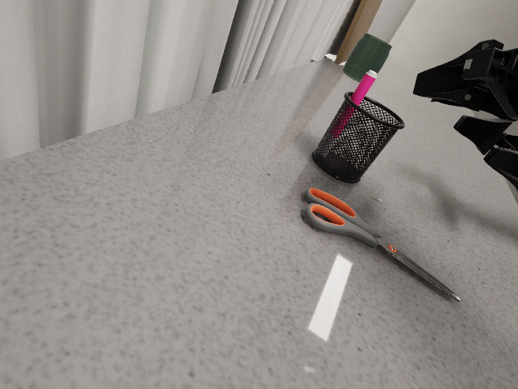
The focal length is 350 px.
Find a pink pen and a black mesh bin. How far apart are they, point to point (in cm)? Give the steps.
Pink pen: at (365, 88), depth ≈ 47.5 cm
Black mesh bin: at (331, 171), depth ≈ 50.9 cm
Offset in the image plane ≈ 11.2 cm
Depth offset = 50.9 - 47.5 = 3.4 cm
Straight-line distance = sqrt(offset in the image plane^2 + depth offset^2) = sqrt(11.2^2 + 3.4^2) = 11.7 cm
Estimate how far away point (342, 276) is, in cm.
35.1
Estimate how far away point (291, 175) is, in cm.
47.1
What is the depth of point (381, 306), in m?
0.34
